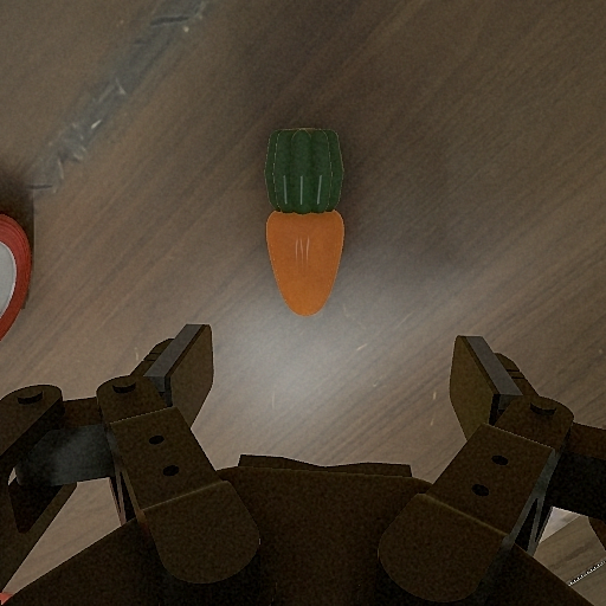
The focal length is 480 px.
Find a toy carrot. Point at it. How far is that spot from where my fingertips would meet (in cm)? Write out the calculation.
Where the fingertips would meet: at (330, 354), depth ~ 15.3 cm
Toy carrot: at (314, 262), depth ~ 23.1 cm
Forward = object depth - fingertip depth = 23.1 - 15.3 = 7.8 cm
Right of the fingertips ~ -0.3 cm
Down from the fingertips ~ -3.6 cm
Straight-line distance = sqrt(forward**2 + right**2 + down**2) = sqrt(7.8**2 + (-0.3)**2 + (-3.6)**2) = 8.6 cm
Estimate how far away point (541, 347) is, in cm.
27.3
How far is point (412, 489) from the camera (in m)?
0.080
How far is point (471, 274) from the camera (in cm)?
26.3
